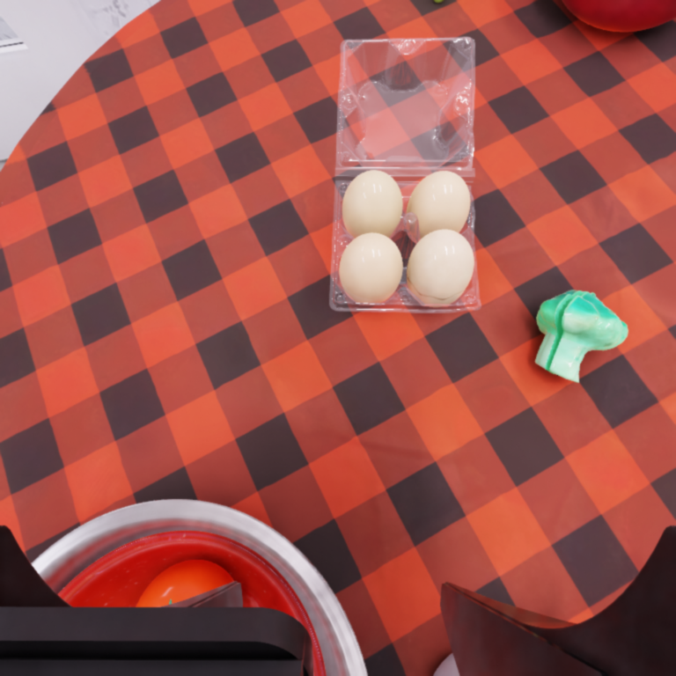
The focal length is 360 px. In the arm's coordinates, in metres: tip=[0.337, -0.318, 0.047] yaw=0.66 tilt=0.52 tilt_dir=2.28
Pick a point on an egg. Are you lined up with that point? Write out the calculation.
Egg: at (364, 267)
Spot straight below the gripper: (347, 519)
Gap right in the picture ≈ 0.014 m
Gap up in the picture ≈ 0.159 m
Picture right, in the arm's axes = (cos(yaw), sin(yaw)) = (cos(0.66), sin(0.66)) = (0.790, 0.613)
Picture up, in the arm's axes = (-sin(yaw), cos(yaw)) = (-0.613, 0.790)
Move = gap right * picture right + gap up * picture up = 0.014 * (0.790, 0.613) + 0.159 * (-0.613, 0.790) = (-0.086, 0.134) m
New position = tip + move = (0.337, -0.318) + (-0.086, 0.134) = (0.251, -0.184) m
Length of the move = sqrt((-0.086)^2 + 0.134^2) = 0.159 m
Lined up (within 0.02 m)? 0.159 >= 0.02, so no
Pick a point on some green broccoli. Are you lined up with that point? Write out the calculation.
Green broccoli: at (577, 326)
Spot straight below the gripper: (347, 519)
Gap right in the picture ≈ 0.150 m
Gap up in the picture ≈ 0.123 m
Picture right, in the arm's axes = (cos(yaw), sin(yaw)) = (cos(0.66), sin(0.66)) = (0.790, 0.613)
Picture up, in the arm's axes = (-sin(yaw), cos(yaw)) = (-0.613, 0.790)
Move = gap right * picture right + gap up * picture up = 0.150 * (0.790, 0.613) + 0.123 * (-0.613, 0.790) = (0.043, 0.189) m
New position = tip + move = (0.337, -0.318) + (0.043, 0.189) = (0.380, -0.129) m
Length of the move = sqrt(0.043^2 + 0.189^2) = 0.194 m
Lined up (within 0.02 m)? 0.194 >= 0.02, so no
